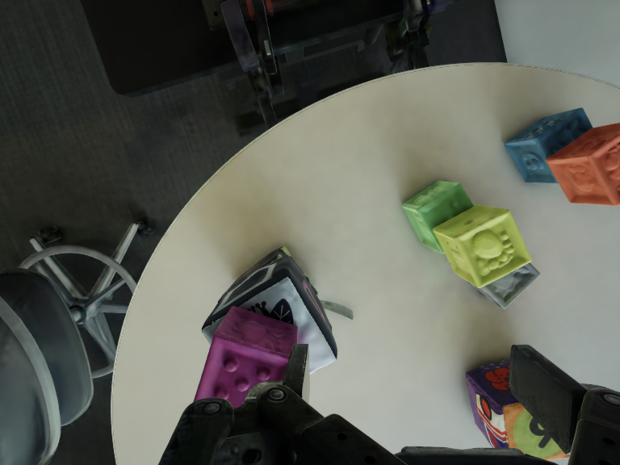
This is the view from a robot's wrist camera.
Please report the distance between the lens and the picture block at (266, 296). Approx. 10.4 inches.
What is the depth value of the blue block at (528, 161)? Approx. 15.3 inches.
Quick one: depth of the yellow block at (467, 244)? Approx. 12.3 inches.
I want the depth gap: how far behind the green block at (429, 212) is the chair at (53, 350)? Approx. 22.8 inches.
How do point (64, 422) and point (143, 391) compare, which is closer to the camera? Point (143, 391).
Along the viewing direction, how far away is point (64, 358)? Approx. 37.2 inches.
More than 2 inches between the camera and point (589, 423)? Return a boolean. True
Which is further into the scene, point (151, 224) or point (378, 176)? Point (151, 224).
